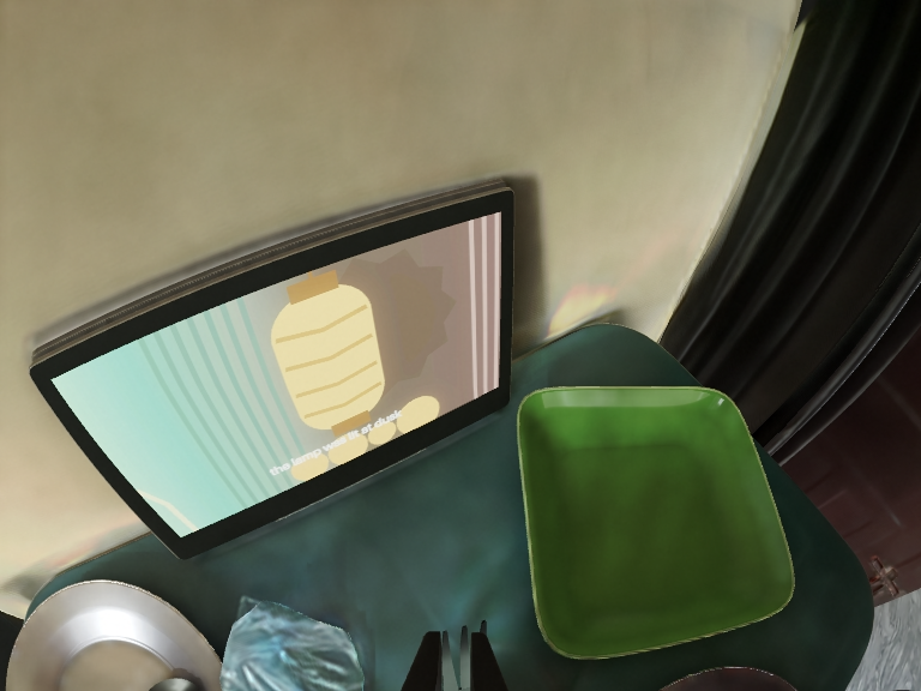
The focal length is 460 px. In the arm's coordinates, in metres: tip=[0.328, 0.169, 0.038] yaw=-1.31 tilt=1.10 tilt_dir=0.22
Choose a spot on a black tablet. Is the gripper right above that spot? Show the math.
Black tablet: at (290, 331)
Spot straight below the gripper: (448, 651)
Gap right in the picture ≈ -0.080 m
Gap up in the picture ≈ 0.141 m
Picture right, in the arm's axes = (cos(yaw), sin(yaw)) = (cos(-1.31), sin(-1.31)) = (0.258, -0.966)
Picture up, in the arm's axes = (-sin(yaw), cos(yaw)) = (0.966, 0.258)
Move = gap right * picture right + gap up * picture up = -0.080 * (0.258, -0.966) + 0.141 * (0.966, 0.258) = (0.116, 0.114) m
Target = tip + move = (0.328, 0.169) + (0.116, 0.114) = (0.444, 0.283) m
Length of the move = sqrt(0.116^2 + 0.114^2) = 0.163 m
Lined up (within 0.02 m)? 0.163 >= 0.02, so no
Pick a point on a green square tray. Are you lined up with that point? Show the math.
Green square tray: at (636, 503)
Spot straight below the gripper: (448, 651)
Gap right in the picture ≈ 0.158 m
Gap up in the picture ≈ 0.117 m
Picture right, in the arm's axes = (cos(yaw), sin(yaw)) = (cos(-1.31), sin(-1.31)) = (0.258, -0.966)
Picture up, in the arm's axes = (-sin(yaw), cos(yaw)) = (0.966, 0.258)
Move = gap right * picture right + gap up * picture up = 0.158 * (0.258, -0.966) + 0.117 * (0.966, 0.258) = (0.154, -0.122) m
Target = tip + move = (0.328, 0.169) + (0.154, -0.122) = (0.482, 0.047) m
Length of the move = sqrt(0.154^2 + (-0.122)^2) = 0.196 m
Lined up (within 0.02 m)? 0.196 >= 0.02, so no
